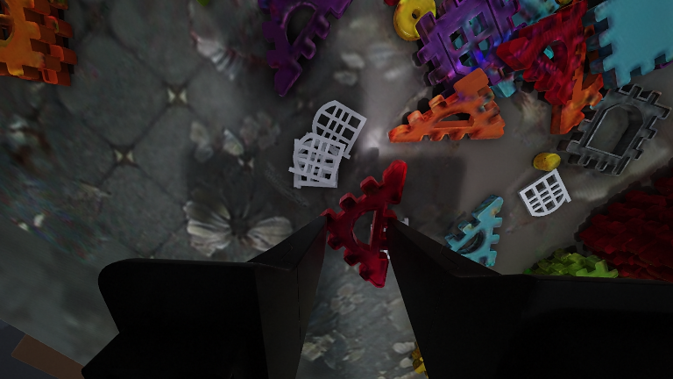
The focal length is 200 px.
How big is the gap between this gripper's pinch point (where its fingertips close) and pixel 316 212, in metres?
0.048

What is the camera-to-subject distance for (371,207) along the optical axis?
0.103m

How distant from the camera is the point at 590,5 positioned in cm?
12.0

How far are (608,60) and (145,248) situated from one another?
12.92 inches

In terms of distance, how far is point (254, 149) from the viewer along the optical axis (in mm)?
137

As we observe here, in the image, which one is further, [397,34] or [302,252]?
[397,34]

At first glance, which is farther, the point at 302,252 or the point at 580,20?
the point at 580,20

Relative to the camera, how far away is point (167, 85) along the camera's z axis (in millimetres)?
125

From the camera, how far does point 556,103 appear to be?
131 millimetres

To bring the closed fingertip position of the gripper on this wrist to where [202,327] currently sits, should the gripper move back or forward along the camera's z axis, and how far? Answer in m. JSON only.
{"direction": "back", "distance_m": 0.070}

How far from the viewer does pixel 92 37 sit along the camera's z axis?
0.386 ft

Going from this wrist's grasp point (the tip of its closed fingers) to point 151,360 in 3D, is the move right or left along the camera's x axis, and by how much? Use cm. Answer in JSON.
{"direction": "left", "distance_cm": 4.0}

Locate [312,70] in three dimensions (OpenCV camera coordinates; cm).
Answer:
(-1.5, -7.4, 12.5)

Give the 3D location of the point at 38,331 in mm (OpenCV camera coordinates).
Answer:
(-256, 122, 173)

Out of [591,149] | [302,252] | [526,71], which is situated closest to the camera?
[302,252]

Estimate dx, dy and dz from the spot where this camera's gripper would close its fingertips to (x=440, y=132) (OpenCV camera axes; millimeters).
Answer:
(58, -56, 21)

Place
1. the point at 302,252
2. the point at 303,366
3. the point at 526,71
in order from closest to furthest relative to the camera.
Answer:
the point at 302,252 → the point at 526,71 → the point at 303,366

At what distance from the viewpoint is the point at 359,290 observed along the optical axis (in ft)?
0.561

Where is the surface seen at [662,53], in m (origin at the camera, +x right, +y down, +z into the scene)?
(0.188, -0.078, 0.116)

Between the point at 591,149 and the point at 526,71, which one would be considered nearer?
the point at 526,71

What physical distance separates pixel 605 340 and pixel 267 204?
5.88 inches

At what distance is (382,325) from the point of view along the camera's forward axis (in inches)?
7.15

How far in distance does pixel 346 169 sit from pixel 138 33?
0.147 m

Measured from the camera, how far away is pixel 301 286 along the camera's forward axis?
63mm

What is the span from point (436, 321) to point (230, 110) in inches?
5.94

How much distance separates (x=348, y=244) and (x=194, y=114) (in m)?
0.127

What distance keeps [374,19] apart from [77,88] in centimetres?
18.6
